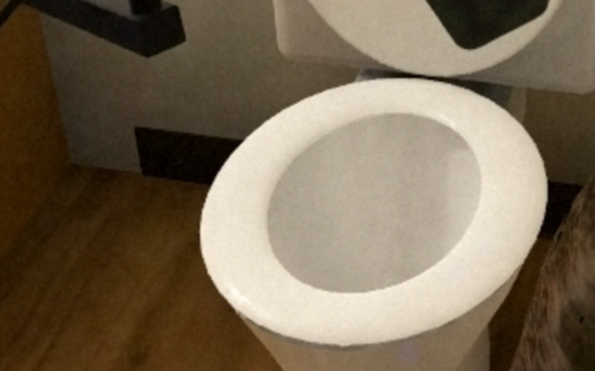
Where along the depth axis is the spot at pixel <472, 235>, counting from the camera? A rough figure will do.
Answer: The depth is 1.4 meters.
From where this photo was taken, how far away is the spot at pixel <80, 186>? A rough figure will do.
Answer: It's roughly 2.2 meters from the lens.
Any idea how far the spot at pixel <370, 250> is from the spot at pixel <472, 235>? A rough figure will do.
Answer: Just about 0.3 meters.
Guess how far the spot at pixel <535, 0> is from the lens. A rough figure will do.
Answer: 0.3 meters from the camera.
